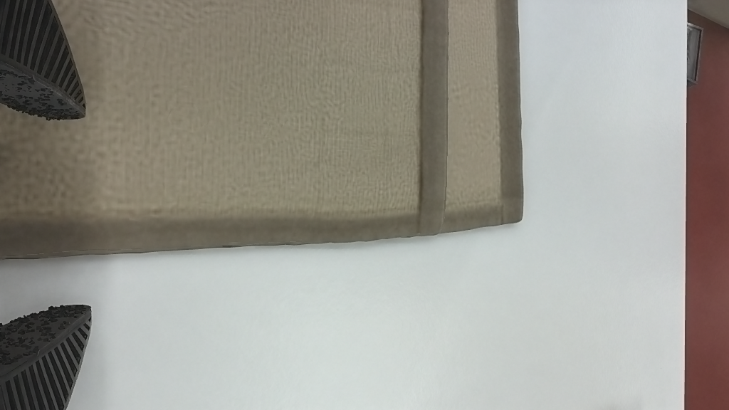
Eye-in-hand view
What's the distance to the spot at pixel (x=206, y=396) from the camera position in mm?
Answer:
Approximately 232 millimetres.
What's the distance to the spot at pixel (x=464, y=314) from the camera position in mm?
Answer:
Approximately 313 millimetres.
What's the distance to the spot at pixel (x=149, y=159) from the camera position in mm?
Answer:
Approximately 215 millimetres.
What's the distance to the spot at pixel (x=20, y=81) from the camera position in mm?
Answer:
Approximately 147 millimetres.
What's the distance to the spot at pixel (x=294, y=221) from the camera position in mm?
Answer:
Approximately 249 millimetres.
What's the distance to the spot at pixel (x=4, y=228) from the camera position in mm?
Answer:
Approximately 189 millimetres.
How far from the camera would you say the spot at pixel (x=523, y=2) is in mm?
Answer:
About 343 millimetres.
